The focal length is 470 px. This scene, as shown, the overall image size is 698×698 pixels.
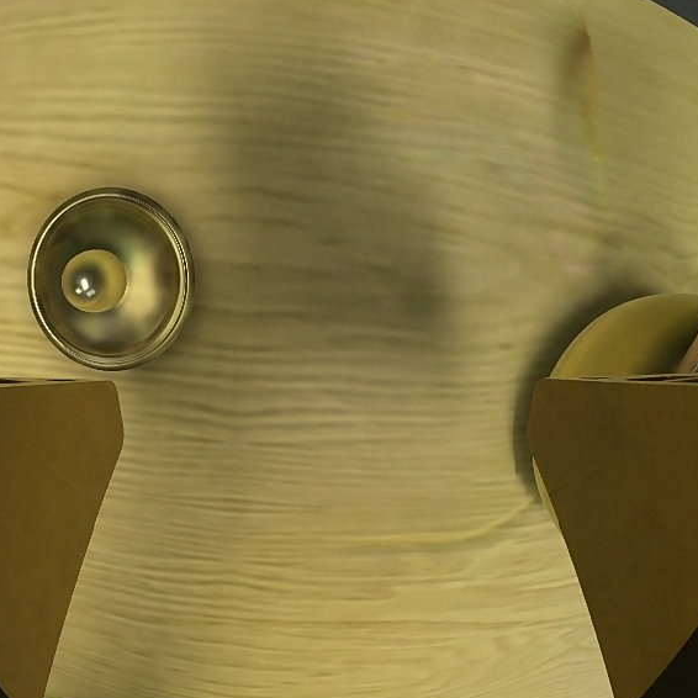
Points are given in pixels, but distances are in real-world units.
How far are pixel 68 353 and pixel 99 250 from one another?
1.96 inches

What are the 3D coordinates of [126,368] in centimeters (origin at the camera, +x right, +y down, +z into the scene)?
(-9.2, 0.9, 17.9)

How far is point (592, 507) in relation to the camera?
69 mm

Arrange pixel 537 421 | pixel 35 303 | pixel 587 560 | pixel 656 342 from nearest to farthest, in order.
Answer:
pixel 587 560, pixel 537 421, pixel 656 342, pixel 35 303

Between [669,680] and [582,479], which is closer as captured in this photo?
[669,680]

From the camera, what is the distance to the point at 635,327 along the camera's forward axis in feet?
0.521

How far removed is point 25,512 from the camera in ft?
0.172

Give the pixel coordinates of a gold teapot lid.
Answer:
[119,241]

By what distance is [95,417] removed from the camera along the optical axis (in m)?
0.076

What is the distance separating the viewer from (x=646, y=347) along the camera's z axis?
0.486 ft

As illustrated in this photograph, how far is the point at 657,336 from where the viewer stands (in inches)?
5.81

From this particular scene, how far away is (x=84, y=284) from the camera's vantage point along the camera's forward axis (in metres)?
0.145

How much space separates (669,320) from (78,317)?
9.10 inches

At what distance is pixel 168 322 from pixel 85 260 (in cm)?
4.3

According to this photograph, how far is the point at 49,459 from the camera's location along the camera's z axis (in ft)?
0.197

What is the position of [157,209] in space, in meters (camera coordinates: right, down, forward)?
(-0.076, -0.055, 0.169)

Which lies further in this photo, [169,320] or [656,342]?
[169,320]
